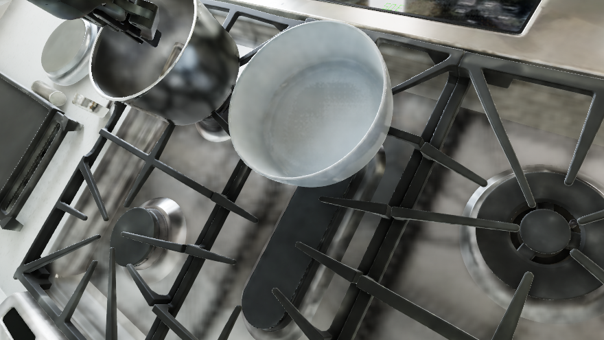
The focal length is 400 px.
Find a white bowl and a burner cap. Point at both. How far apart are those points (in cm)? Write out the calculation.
White bowl: pixel (342, 91), depth ≈ 45.1 cm
Burner cap: pixel (550, 224), depth ≈ 35.5 cm
Gap in the image plane ≈ 22.8 cm
Depth gap = 45.1 − 35.5 = 9.6 cm
Straight-line distance = √(gap in the image plane² + depth gap²) = √(22.8² + 9.6²) = 24.7 cm
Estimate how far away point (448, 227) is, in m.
0.432
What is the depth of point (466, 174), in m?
0.373
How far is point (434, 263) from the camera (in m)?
0.427
